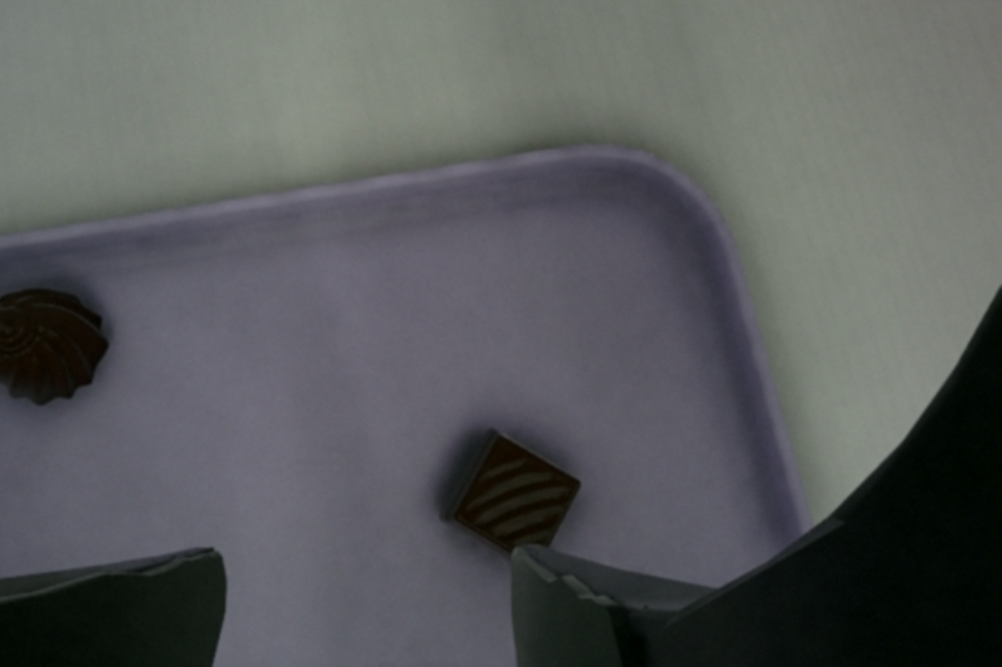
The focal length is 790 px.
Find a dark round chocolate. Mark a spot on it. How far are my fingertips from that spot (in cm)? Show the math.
Where the fingertips would meet: at (361, 534), depth ≈ 10.9 cm
Dark round chocolate: at (26, 323), depth ≈ 18.6 cm
Ahead = object depth − fingertip depth = 18.6 − 10.9 = 7.7 cm
Right of the fingertips ≈ -8.5 cm
Down from the fingertips ≈ -2.7 cm
Total distance = √(ahead² + right² + down²) = √(7.7² + (-8.5)² + (-2.7)²) = 11.8 cm
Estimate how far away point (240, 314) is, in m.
0.210
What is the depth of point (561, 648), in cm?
6.8
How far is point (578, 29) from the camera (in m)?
0.235
